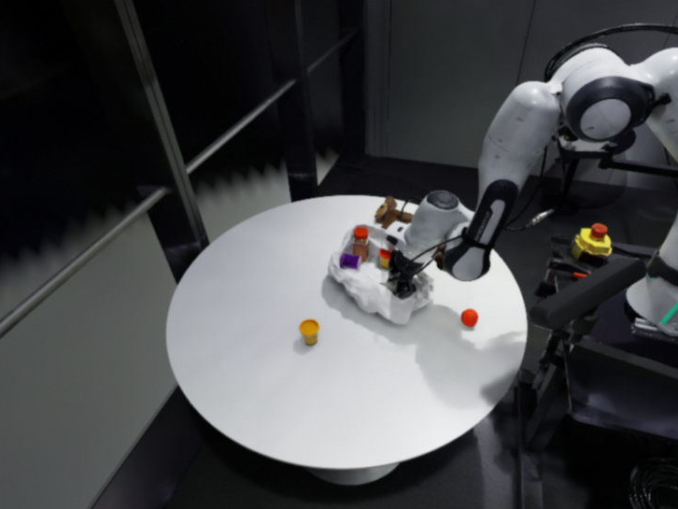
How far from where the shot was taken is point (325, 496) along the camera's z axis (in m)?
1.52

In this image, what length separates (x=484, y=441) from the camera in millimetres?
1634

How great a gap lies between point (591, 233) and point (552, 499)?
94.7 centimetres

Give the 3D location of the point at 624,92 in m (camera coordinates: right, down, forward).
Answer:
(0.430, -0.243, 0.644)

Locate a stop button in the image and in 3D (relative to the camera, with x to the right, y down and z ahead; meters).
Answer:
(586,241), at (0.665, -0.036, 1.155)

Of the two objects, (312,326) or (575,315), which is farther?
(312,326)

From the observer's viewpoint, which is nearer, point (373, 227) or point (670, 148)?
point (670, 148)

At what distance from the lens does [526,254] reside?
2406mm

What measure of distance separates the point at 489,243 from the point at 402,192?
2.10m

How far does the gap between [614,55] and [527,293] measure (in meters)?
1.64

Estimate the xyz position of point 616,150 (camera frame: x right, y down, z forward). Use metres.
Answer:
(1.467, -0.547, 2.260)

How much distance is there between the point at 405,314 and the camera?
1.11 m

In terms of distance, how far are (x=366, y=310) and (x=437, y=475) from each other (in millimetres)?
792

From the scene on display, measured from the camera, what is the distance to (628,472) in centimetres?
152.5

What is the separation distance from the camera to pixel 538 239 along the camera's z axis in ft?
8.19

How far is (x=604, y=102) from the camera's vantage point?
0.65 m

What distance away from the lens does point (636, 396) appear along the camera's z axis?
2.884 ft

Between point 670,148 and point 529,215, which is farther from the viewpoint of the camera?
point 529,215
